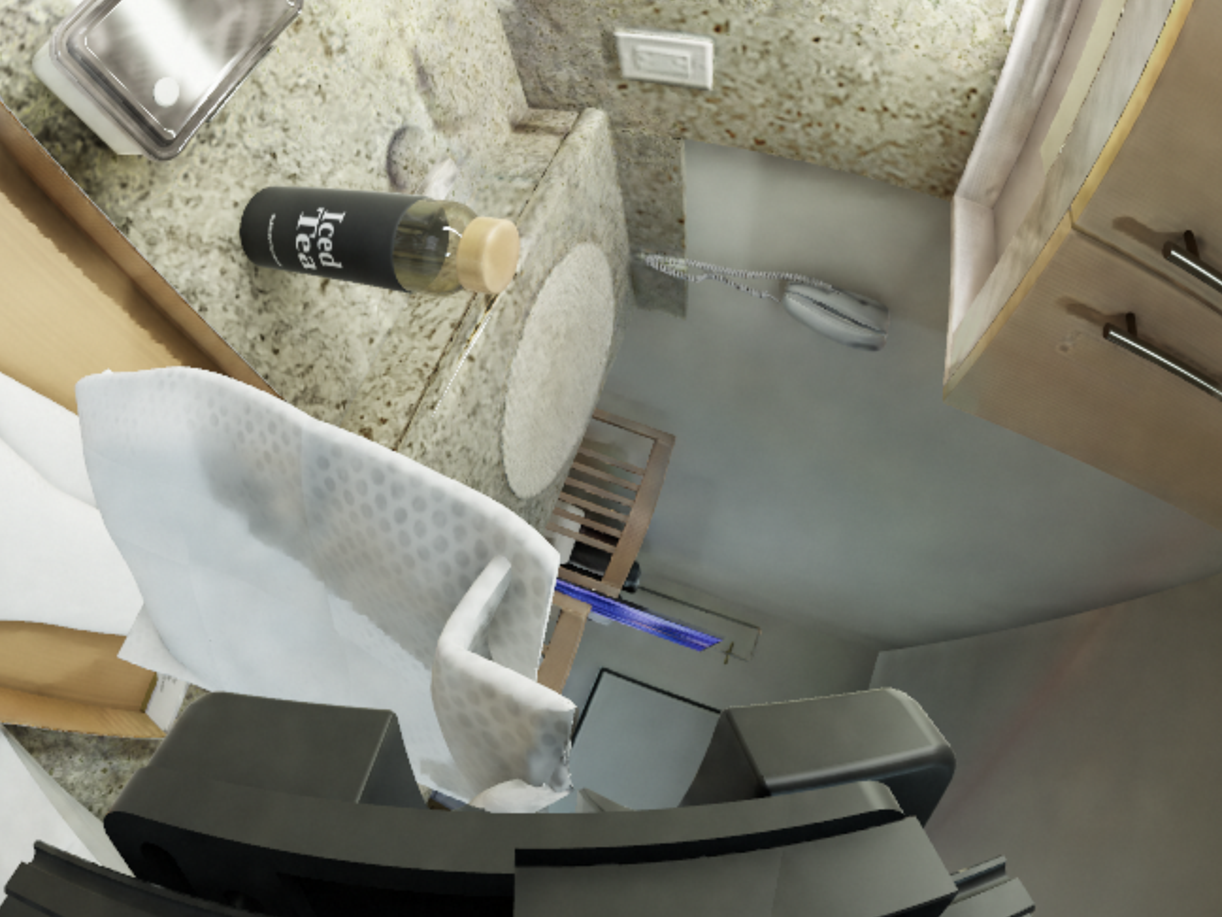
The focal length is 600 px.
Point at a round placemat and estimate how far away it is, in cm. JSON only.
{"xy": [538, 433], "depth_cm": 84.1}
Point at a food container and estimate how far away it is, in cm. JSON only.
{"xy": [161, 53], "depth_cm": 23.5}
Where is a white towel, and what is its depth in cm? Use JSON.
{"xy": [391, 565], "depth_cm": 16.0}
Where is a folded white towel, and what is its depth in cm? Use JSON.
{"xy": [55, 446], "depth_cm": 29.8}
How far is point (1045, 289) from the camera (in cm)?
30.6
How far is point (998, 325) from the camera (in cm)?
37.2
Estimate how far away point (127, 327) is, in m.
0.347
